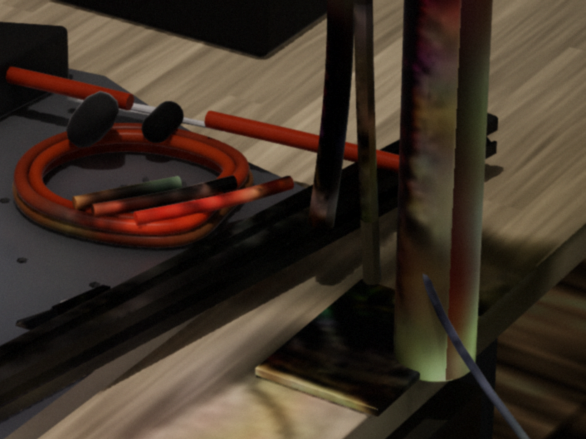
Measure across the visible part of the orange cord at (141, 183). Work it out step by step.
Real size ≈ 10.6 cm
Edge pixels: (29, 217), (241, 153)
Size in pixels = √((241 - 29)² + (217 - 153)²) = 221 px
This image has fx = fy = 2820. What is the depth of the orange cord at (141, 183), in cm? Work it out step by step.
Depth = focal length · real size / size in pixels = 2820 · 10.6 / 221 = 135.3 cm
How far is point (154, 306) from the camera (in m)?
1.182
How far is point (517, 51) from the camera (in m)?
1.451
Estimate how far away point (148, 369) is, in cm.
119.2
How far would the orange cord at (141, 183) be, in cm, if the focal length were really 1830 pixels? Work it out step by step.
Depth = focal length · real size / size in pixels = 1830 · 10.6 / 221 = 87.8 cm
